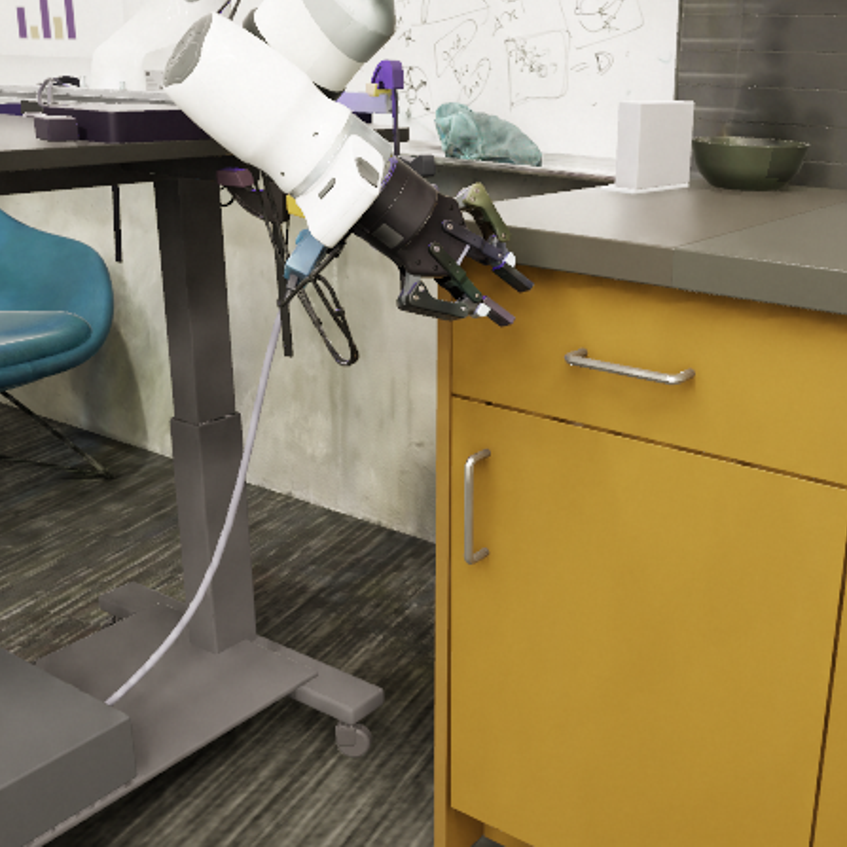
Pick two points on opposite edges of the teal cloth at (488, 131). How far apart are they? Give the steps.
Physical span ≈ 8.7 cm
Endpoints: (485, 160), (491, 114)
Span in the image = √((491 - 485)² + (160 - 114)²) = 46 px
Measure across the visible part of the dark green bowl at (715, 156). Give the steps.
Physical span ≈ 14.4 cm
Endpoints: (693, 161), (801, 167)
Span in the image = √((801 - 693)² + (167 - 161)²) = 108 px
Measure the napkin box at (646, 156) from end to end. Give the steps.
Physical span ≈ 11.5 cm
Endpoints: (644, 193), (650, 100)
Span in the image = √((650 - 644)² + (193 - 100)²) = 93 px
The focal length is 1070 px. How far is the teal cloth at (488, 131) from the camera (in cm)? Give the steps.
Depth = focal length · physical span / span in the image = 1070 · 8.7 / 46 = 202.4 cm
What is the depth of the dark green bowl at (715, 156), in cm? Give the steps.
Depth = focal length · physical span / span in the image = 1070 · 14.4 / 108 = 142.7 cm
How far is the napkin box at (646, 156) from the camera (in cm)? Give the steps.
Depth = focal length · physical span / span in the image = 1070 · 11.5 / 93 = 132.3 cm
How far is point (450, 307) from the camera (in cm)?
94.7
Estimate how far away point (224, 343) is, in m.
1.516
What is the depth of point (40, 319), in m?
2.402
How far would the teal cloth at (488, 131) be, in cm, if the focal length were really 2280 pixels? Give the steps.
Depth = focal length · physical span / span in the image = 2280 · 8.7 / 46 = 431.2 cm
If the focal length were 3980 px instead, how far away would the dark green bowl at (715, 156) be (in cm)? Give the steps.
Depth = focal length · physical span / span in the image = 3980 · 14.4 / 108 = 530.7 cm
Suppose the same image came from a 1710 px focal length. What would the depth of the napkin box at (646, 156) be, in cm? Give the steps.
Depth = focal length · physical span / span in the image = 1710 · 11.5 / 93 = 211.5 cm
